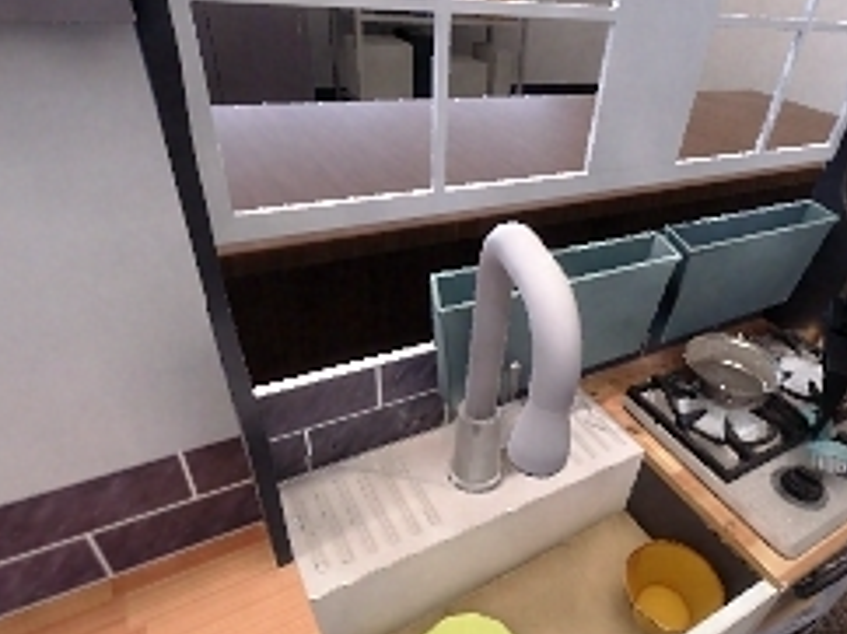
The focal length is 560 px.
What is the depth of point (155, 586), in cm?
38.7
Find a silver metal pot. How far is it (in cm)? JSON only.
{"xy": [726, 369], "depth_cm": 61.1}
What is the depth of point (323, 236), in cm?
51.1
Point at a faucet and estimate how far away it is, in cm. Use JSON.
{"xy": [533, 429], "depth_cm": 30.5}
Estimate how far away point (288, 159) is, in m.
0.659
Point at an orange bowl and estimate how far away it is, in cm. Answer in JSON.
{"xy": [663, 604], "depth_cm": 51.2}
